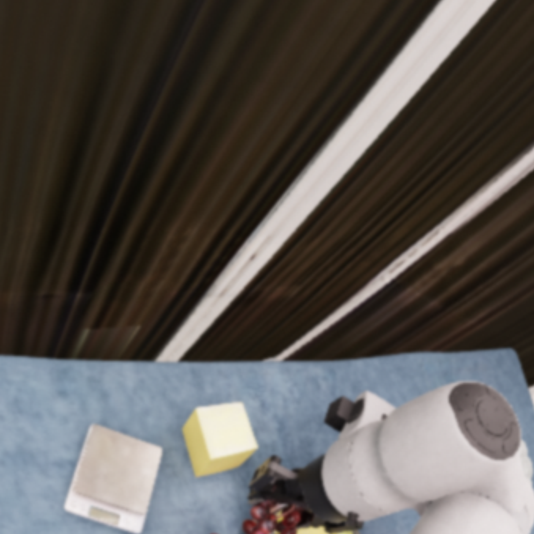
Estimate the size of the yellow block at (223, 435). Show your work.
Actual span ≈ 9.0 cm
Edges: (187, 445), (250, 428)
Apparent span = √((250 − 187)² + (445 − 428)²) = 65 px
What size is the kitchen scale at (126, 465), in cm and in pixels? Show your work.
Actual span ≈ 10.5 cm
Edges: (75, 466), (152, 490)
Apparent span = √((152 − 75)² + (490 − 466)²) = 81 px
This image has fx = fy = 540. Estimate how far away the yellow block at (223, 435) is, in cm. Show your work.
Depth = focal length × actual span / apparent span = 540 × 9.0 / 65 = 74.8 cm
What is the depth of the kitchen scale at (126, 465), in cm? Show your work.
Depth = focal length × actual span / apparent span = 540 × 10.5 / 81 = 70.0 cm
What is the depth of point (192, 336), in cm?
113.6
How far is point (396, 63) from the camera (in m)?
0.542
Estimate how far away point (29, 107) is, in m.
0.497
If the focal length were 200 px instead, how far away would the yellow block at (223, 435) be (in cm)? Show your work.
Depth = focal length × actual span / apparent span = 200 × 9.0 / 65 = 27.7 cm
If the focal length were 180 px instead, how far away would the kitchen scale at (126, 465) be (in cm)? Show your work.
Depth = focal length × actual span / apparent span = 180 × 10.5 / 81 = 23.3 cm
